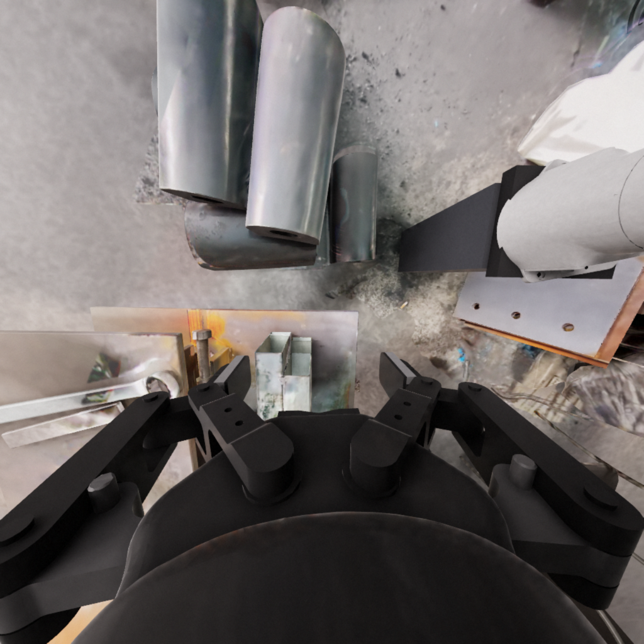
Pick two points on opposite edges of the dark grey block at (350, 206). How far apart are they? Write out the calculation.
Physical span ≈ 14.6 cm
Edges: (330, 206), (376, 208)
Span in the image = √((376 - 330)² + (208 - 206)²) = 46 px
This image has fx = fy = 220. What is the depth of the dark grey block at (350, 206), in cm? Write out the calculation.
Distance from the camera = focal length · physical span / span in the image = 220 · 14.6 / 46 = 69.8 cm
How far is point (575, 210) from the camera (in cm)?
26.6
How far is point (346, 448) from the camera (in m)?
0.066
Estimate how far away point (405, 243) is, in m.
0.743
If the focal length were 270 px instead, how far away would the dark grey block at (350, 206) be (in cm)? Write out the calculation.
Distance from the camera = focal length · physical span / span in the image = 270 · 14.6 / 46 = 85.7 cm
